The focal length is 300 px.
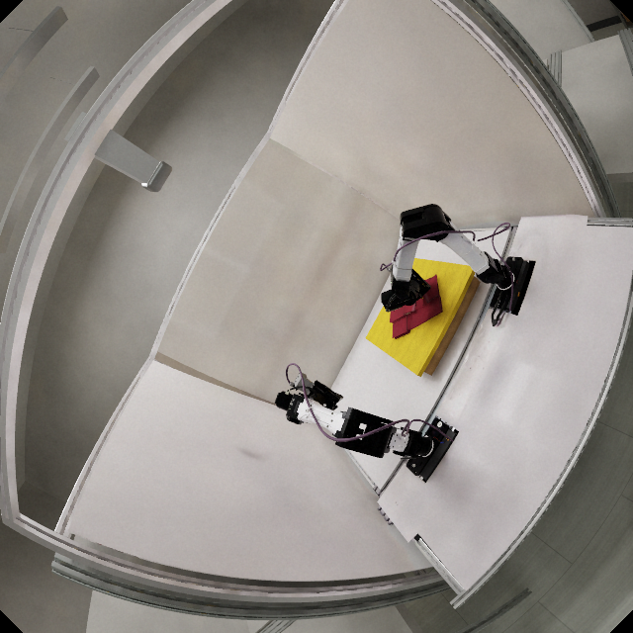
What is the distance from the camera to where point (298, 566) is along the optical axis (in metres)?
0.527

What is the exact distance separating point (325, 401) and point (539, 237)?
930 millimetres

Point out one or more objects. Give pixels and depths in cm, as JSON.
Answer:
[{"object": "yellow rectangular slab", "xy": [424, 351], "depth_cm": 99.9}]

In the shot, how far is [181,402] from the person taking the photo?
1061mm

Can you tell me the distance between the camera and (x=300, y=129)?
1.108 meters

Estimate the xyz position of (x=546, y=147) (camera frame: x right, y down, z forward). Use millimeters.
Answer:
(625, -458, 544)

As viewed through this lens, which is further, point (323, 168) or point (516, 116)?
point (323, 168)

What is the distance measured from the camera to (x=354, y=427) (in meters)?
0.631

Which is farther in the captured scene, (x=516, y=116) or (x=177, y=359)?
(x=177, y=359)

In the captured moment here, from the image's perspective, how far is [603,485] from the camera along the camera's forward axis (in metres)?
0.692

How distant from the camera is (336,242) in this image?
1.485 m

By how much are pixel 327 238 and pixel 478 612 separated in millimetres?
2127

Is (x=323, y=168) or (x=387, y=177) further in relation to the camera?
(x=323, y=168)

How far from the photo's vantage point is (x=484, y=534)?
552mm

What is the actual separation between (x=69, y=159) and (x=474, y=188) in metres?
1.161

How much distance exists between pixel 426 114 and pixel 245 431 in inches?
50.80

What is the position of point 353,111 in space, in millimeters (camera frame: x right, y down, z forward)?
(128, -709, 854)

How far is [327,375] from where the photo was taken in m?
1.594
